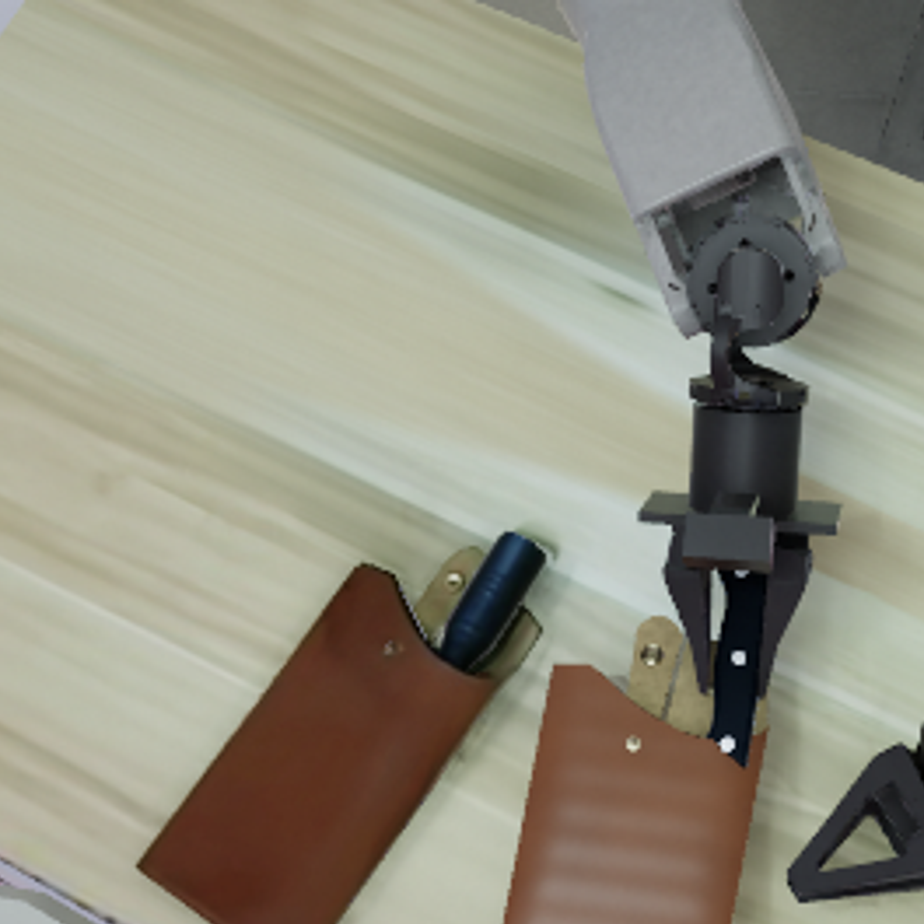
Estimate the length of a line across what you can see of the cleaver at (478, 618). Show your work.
True span ≈ 8.4 cm
Edge pixels: (451, 663), (528, 539)
Span in the image = sqrt((528 - 451)^2 + (663 - 539)^2) = 146 px
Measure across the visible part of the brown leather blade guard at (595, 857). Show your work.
True span ≈ 11.9 cm
Edge pixels: (518, 843), (738, 885)
Span in the image = sqrt((738 - 518)^2 + (885 - 843)^2) = 224 px
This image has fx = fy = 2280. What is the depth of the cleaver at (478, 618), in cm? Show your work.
Distance = focal length * true span / span in the image = 2280 * 8.4 / 146 = 131.2 cm
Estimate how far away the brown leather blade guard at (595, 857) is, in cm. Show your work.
Distance = focal length * true span / span in the image = 2280 * 11.9 / 224 = 121.1 cm
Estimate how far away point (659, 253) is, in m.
1.165
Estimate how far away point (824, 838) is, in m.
1.168
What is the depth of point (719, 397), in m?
1.145
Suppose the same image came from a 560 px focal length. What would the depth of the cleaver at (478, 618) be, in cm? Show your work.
Distance = focal length * true span / span in the image = 560 * 8.4 / 146 = 32.2 cm
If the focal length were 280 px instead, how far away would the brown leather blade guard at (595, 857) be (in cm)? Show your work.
Distance = focal length * true span / span in the image = 280 * 11.9 / 224 = 14.9 cm
